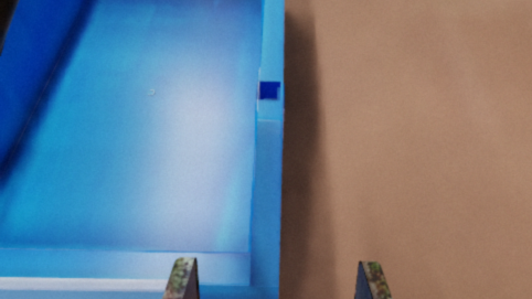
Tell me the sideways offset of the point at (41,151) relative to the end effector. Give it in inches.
left by 7.8in
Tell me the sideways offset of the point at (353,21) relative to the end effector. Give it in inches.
right by 3.3in
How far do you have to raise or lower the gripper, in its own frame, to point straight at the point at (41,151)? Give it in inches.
down by 1.7in
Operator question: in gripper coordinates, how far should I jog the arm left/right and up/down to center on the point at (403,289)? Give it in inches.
right by 3.5in, down by 4.4in
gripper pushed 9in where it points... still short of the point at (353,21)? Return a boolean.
true
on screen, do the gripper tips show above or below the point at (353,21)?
below
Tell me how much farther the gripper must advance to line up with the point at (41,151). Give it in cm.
21.1cm
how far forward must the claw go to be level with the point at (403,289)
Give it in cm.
12.4cm
